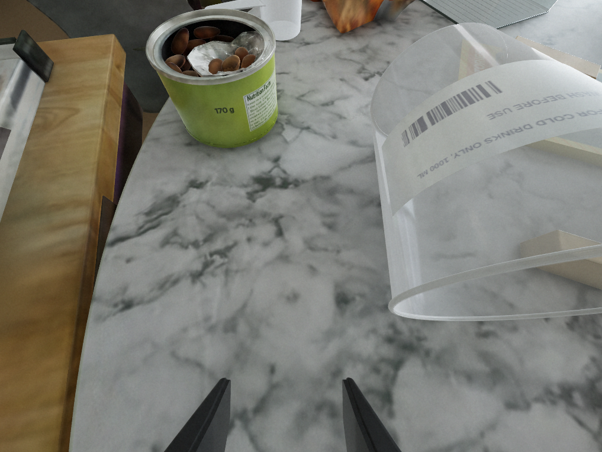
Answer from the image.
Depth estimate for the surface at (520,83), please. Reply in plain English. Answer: Looking through the camera, the surface at (520,83) is about 8.2 cm away.
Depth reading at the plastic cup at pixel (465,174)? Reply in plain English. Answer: The z-distance from the camera to the plastic cup at pixel (465,174) is 7.7 cm.
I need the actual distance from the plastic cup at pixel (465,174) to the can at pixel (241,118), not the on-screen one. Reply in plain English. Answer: The plastic cup at pixel (465,174) and the can at pixel (241,118) sit about 14.4 cm from each other.
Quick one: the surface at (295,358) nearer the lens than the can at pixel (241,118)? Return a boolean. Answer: true
